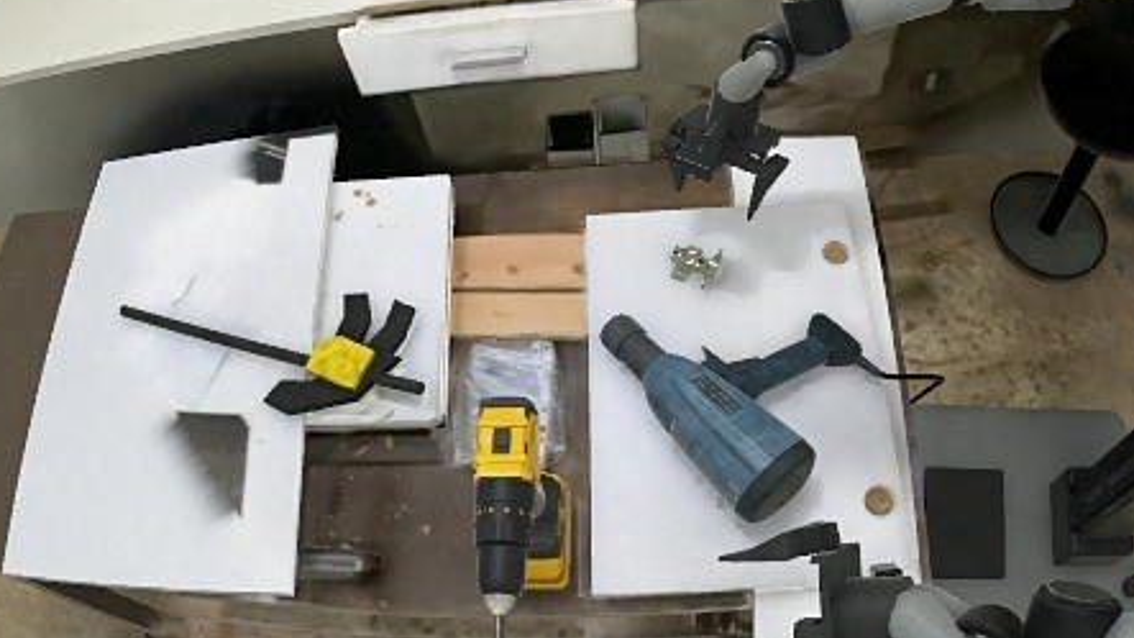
[INFO] the white drawer overall length: 42.1 cm
[INFO] the black round stool depth estimate: 135.0 cm
[INFO] the white drawer camera distance: 115.7 cm
